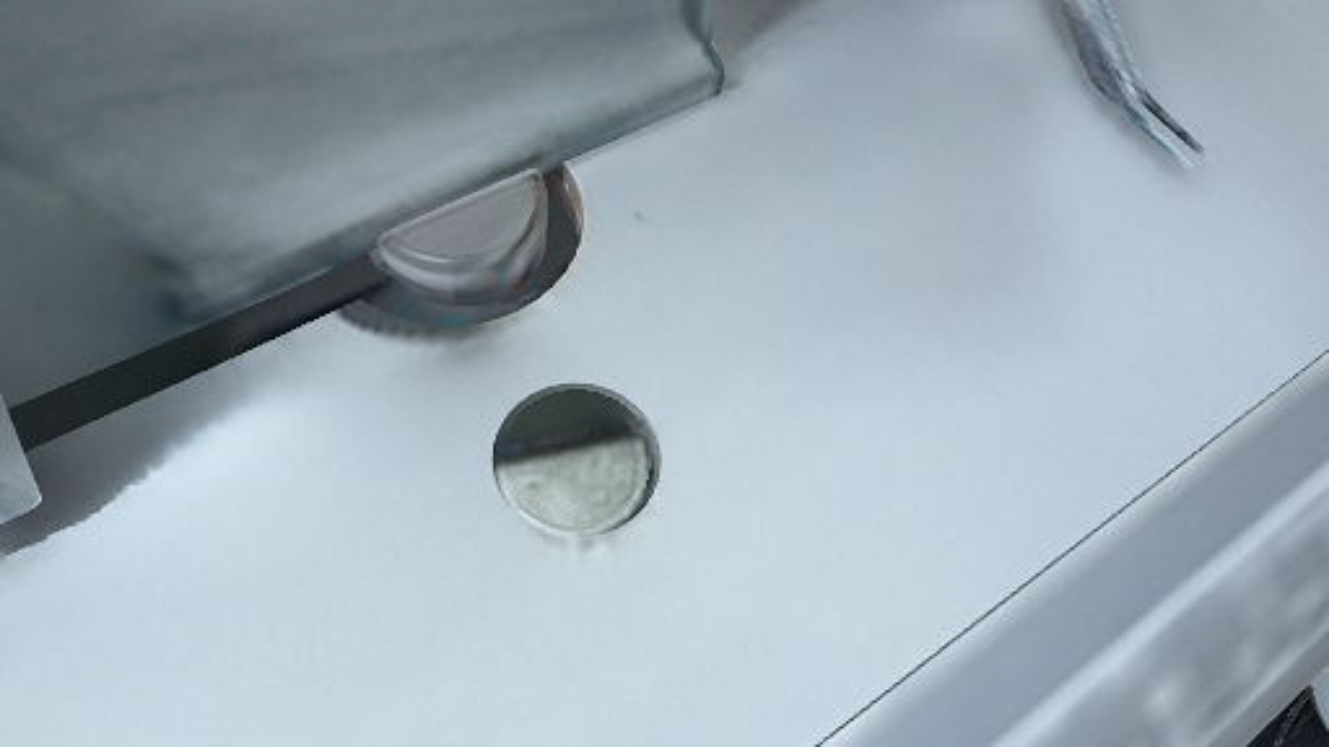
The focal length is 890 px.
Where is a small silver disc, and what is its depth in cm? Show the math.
Pixel: (611, 475)
Edges: (493, 460), (661, 460)
Apparent size = 661 − 493 = 168 px
Real size ≈ 2.6 cm
Distance = focal length × real size / apparent size = 890 × 2.6 / 168 = 13.8 cm
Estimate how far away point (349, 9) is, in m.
0.115
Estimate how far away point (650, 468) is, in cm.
14.0
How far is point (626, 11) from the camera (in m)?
0.148
